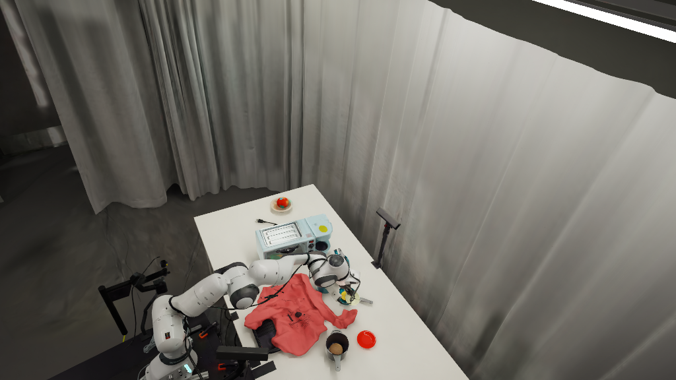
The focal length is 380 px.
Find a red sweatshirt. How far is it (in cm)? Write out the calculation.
Position in the image: (302, 325)
Edges: (279, 348), (319, 291)
Apparent span = √((319 − 279)² + (348 − 291)²) = 70 px
True span ≈ 38.8 cm
Depth = focal length × true span ÷ apparent span = 380 × 38.8 ÷ 70 = 210.6 cm
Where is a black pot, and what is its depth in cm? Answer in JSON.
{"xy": [335, 357], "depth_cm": 179.7}
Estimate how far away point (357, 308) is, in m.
2.105
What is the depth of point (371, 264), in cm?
236.2
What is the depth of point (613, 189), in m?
1.134
